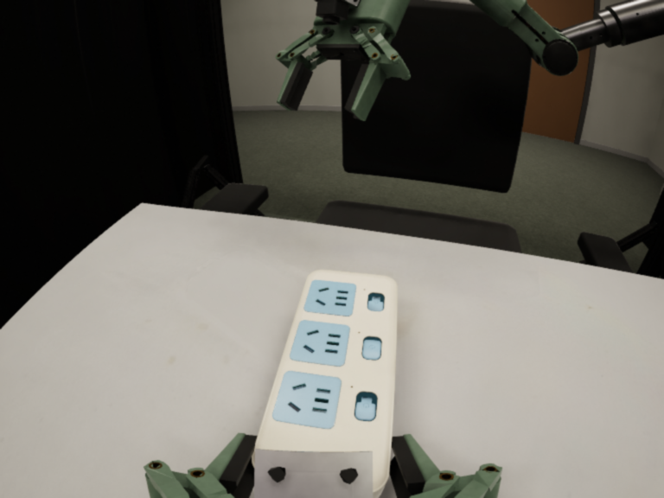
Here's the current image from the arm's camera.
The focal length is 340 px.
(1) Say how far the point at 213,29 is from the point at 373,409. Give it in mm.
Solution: 1453 millimetres
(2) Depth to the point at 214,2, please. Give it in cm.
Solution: 107.9 centimetres
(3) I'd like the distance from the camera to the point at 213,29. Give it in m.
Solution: 1.132 metres
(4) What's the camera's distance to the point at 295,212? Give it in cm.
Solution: 171.4 centimetres
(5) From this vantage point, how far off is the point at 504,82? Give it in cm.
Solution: 62.2 centimetres
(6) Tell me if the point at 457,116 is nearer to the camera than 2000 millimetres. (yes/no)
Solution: yes
